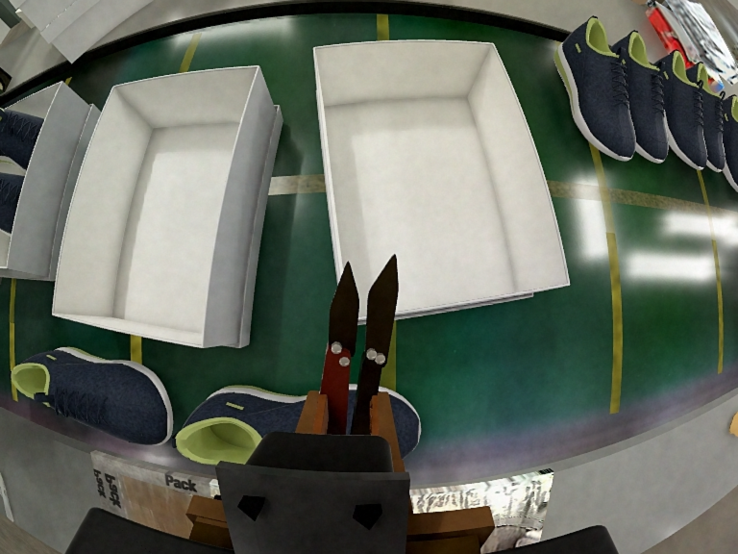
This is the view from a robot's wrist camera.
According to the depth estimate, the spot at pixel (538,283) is 34.8 centimeters from the camera.
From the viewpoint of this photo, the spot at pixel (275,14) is 46.3 centimeters away.
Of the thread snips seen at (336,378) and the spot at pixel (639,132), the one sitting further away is the spot at pixel (639,132).
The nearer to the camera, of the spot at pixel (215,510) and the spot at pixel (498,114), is the spot at pixel (215,510).
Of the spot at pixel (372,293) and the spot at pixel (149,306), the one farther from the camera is the spot at pixel (149,306).
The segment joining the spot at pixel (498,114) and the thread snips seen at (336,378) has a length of 38.5 centimeters.
